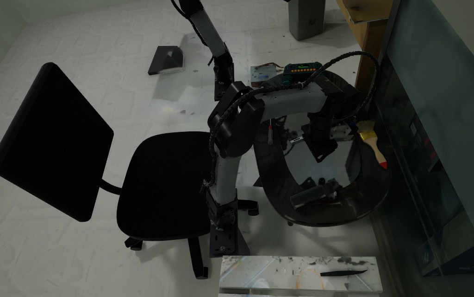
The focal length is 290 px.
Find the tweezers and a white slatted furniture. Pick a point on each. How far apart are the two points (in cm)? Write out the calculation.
Tweezers: at (352, 272), depth ≈ 63.1 cm
White slatted furniture: at (282, 275), depth ≈ 65.6 cm
Gap in the image plane ≈ 15.1 cm
Depth gap = 65.6 − 63.1 = 2.5 cm
Distance = √(gap in the image plane² + depth gap²) = √(15.1² + 2.5²) = 15.3 cm
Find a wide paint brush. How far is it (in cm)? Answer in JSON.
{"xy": [371, 140], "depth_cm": 95.2}
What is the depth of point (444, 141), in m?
0.64
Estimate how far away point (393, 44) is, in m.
0.84
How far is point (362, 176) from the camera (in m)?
0.90
